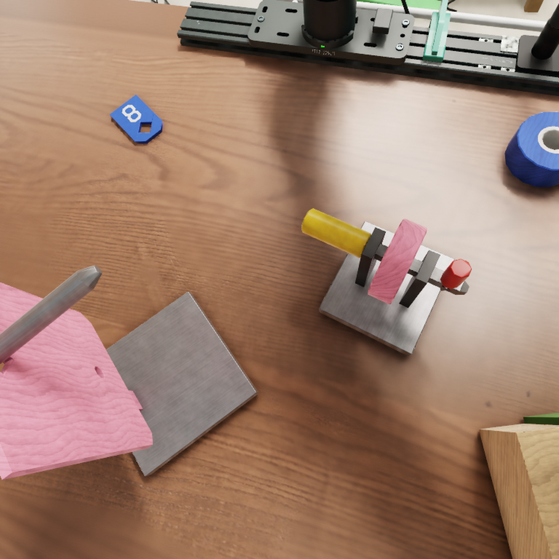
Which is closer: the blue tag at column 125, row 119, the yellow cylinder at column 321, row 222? the yellow cylinder
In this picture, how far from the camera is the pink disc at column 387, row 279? 13.1 inches
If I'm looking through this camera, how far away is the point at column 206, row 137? 20.4 inches
